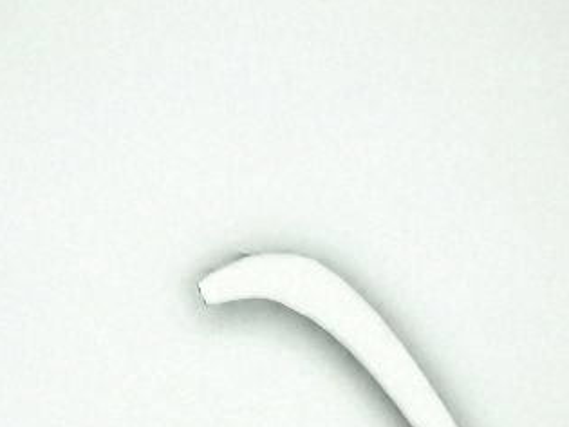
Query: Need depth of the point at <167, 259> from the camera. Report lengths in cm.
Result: 28.6 centimeters
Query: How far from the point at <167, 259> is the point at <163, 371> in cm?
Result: 2.5 centimeters
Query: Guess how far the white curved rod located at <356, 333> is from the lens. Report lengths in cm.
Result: 27.4 centimeters
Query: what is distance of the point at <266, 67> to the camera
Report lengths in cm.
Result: 30.1 centimeters
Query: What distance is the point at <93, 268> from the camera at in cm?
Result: 28.4 centimeters
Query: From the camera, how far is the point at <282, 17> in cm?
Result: 30.4 centimeters
